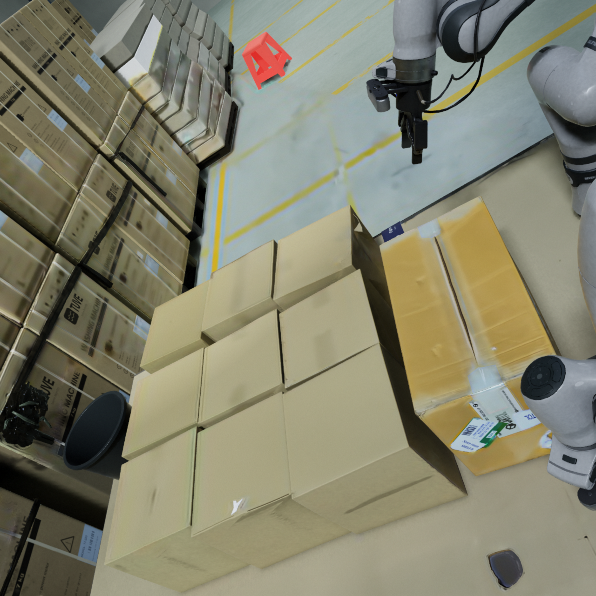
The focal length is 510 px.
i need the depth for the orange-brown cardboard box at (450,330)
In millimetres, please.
Measured from the camera, the orange-brown cardboard box at (450,330) is 989 mm away.
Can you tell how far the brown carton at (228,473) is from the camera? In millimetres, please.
The camera sees the brown carton at (228,473) at a depth of 1134 mm.
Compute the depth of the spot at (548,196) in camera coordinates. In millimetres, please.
Relative to the camera, the spot at (548,196) sits at a depth of 1422 mm.
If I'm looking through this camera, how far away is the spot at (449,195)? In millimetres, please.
In camera coordinates, the spot at (449,195) has a depth of 1681 mm.
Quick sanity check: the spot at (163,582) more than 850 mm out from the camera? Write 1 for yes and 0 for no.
1
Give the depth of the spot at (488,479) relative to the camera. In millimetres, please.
From where the picture was taken, the spot at (488,479) is about 1055 mm away.
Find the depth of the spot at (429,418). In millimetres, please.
Looking through the camera, the spot at (429,418) is about 927 mm away.
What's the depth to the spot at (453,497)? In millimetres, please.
The spot at (453,497) lies at roughly 1057 mm from the camera.
